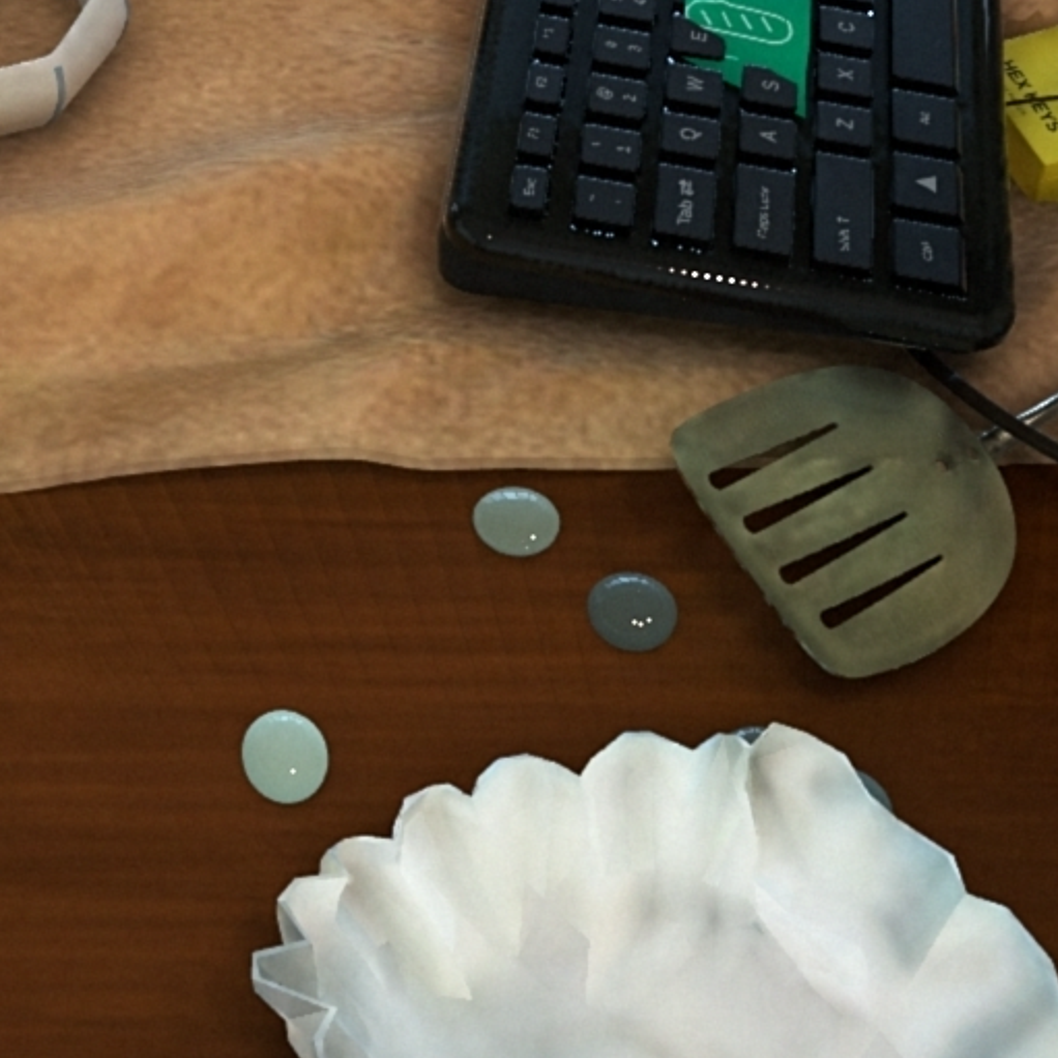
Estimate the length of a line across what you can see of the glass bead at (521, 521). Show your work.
Actual span ≈ 2.0 cm
Edge pixels: (474, 515), (558, 527)
Span in the image = √((558 - 474)² + (527 - 515)²) = 85 px
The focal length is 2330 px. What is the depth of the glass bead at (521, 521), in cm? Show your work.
Depth = focal length × actual span / span in the image = 2330 × 2.0 / 85 = 54.8 cm
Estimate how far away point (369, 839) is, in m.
0.442
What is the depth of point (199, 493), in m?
0.541
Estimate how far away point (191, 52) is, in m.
0.625
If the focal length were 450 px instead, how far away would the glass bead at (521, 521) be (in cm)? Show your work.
Depth = focal length × actual span / span in the image = 450 × 2.0 / 85 = 10.6 cm
